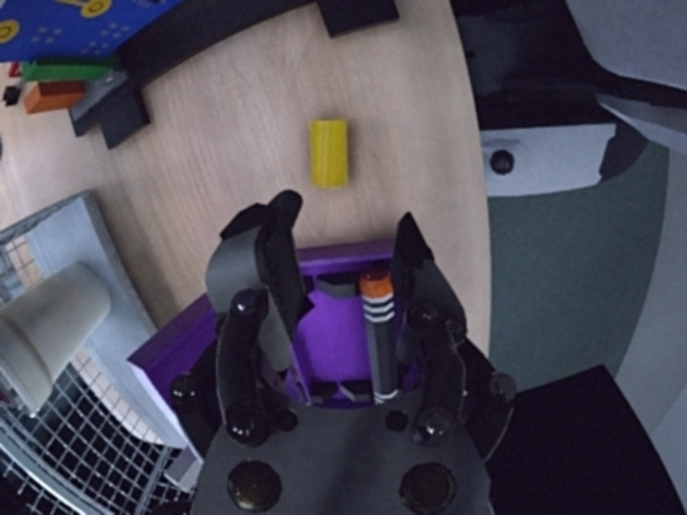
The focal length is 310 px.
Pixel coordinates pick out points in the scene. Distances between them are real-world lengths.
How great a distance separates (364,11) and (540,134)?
461mm

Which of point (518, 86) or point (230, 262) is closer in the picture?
point (230, 262)

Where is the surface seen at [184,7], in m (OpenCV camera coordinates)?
(-0.109, -0.172, 0.140)

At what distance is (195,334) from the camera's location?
17.4 cm

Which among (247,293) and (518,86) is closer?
(247,293)

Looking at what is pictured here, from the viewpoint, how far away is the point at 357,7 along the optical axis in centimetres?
14.3

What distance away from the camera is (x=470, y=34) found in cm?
45.9

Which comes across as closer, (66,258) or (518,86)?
(66,258)

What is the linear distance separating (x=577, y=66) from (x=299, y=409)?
1.975 ft

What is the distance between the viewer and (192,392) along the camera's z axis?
7.4 cm

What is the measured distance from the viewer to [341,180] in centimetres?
18.7

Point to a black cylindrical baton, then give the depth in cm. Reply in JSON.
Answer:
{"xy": [385, 349], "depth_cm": 22.4}

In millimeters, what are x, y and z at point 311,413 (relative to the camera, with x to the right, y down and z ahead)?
(-7, 37, 66)

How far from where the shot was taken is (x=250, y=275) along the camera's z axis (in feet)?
0.281

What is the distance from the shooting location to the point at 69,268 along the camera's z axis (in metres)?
0.208

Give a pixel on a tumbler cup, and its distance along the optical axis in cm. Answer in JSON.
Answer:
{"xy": [24, 337], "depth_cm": 13.3}

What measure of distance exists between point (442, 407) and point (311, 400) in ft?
0.800

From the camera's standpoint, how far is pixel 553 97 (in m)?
0.548

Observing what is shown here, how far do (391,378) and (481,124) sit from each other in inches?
17.93
